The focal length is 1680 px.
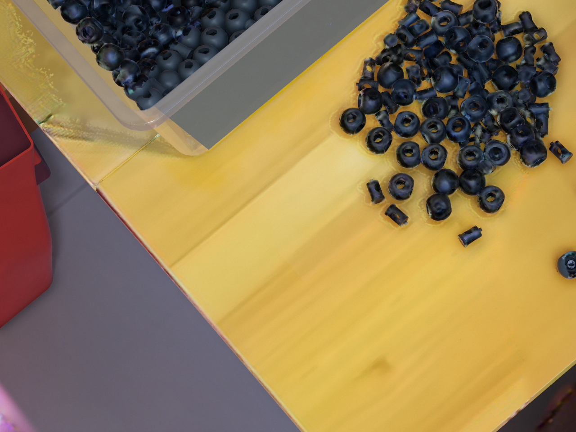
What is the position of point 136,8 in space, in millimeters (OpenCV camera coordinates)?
(-99, -135, 1097)

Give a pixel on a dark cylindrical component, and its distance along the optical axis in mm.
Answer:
(555, 145), 1085 mm

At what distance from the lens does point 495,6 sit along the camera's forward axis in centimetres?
110.5

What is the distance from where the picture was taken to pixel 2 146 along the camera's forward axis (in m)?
1.371

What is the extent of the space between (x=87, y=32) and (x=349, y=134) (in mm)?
183

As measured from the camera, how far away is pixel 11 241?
145.6cm

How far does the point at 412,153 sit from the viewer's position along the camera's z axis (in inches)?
42.79

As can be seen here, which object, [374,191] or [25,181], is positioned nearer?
[374,191]

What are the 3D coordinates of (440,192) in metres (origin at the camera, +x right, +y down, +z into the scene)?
(0.098, -0.015, 1.079)

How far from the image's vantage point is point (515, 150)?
3.566 feet

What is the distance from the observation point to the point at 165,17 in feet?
3.660

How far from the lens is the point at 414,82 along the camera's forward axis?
1.113m

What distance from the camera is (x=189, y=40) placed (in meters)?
1.082

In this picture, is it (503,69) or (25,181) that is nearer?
(503,69)

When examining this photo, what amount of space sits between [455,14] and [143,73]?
0.216 metres

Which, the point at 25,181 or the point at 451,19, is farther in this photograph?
the point at 25,181

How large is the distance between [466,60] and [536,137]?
0.070 metres

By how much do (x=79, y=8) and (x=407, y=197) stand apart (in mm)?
247
